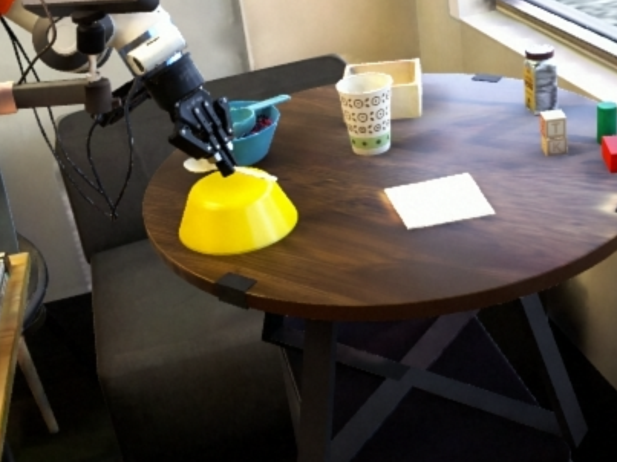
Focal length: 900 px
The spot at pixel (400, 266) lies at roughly 1.16 m from the camera.
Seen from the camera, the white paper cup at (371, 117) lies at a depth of 1.41 m.
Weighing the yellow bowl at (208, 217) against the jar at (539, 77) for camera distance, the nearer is the yellow bowl.
